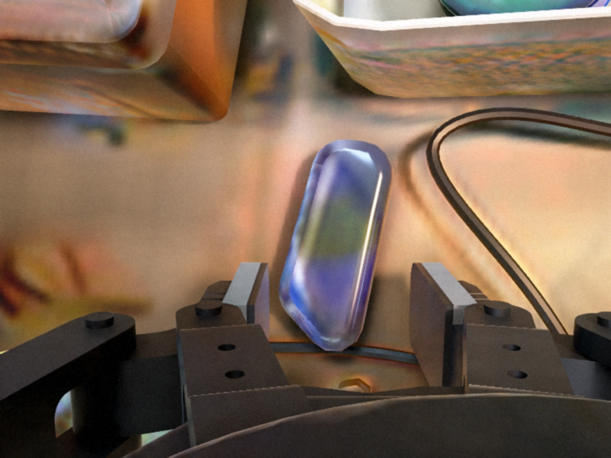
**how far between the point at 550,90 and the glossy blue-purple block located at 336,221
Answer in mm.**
67 millimetres

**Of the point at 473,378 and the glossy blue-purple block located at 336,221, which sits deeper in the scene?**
the glossy blue-purple block located at 336,221

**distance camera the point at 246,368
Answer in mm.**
80 millimetres

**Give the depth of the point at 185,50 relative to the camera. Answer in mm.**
158 millimetres

